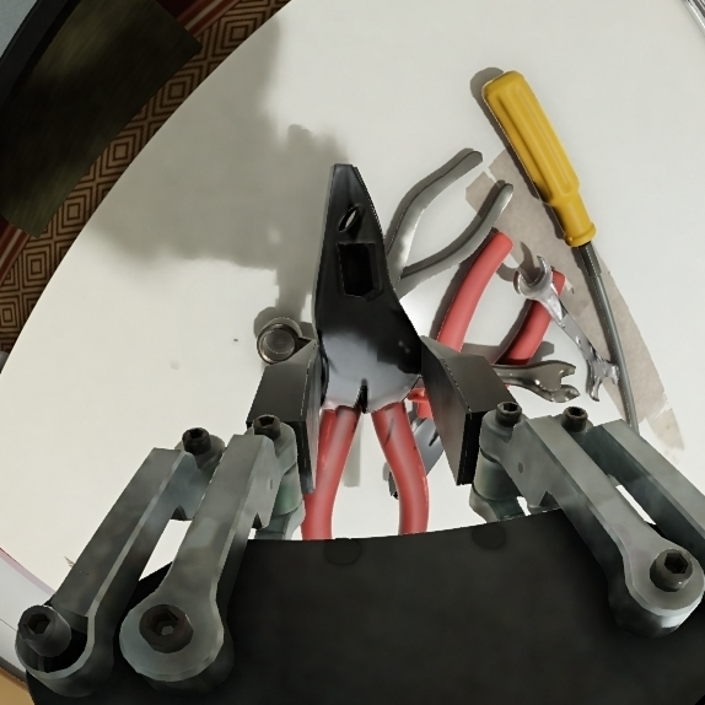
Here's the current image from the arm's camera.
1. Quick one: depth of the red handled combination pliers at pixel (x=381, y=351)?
The camera sees the red handled combination pliers at pixel (x=381, y=351) at a depth of 12.7 centimetres.
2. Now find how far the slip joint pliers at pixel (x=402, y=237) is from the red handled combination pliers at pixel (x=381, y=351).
A string stretched from the red handled combination pliers at pixel (x=381, y=351) to the slip joint pliers at pixel (x=402, y=237) would measure 7.6 centimetres.
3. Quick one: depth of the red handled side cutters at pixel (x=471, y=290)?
The red handled side cutters at pixel (x=471, y=290) lies at roughly 19.0 centimetres from the camera.
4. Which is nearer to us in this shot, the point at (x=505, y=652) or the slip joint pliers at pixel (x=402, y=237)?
Between the point at (x=505, y=652) and the slip joint pliers at pixel (x=402, y=237), the lens is nearest to the point at (x=505, y=652).
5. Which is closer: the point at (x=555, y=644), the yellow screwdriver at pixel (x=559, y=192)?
Looking at the point at (x=555, y=644) and the yellow screwdriver at pixel (x=559, y=192), the camera sits closer to the point at (x=555, y=644).
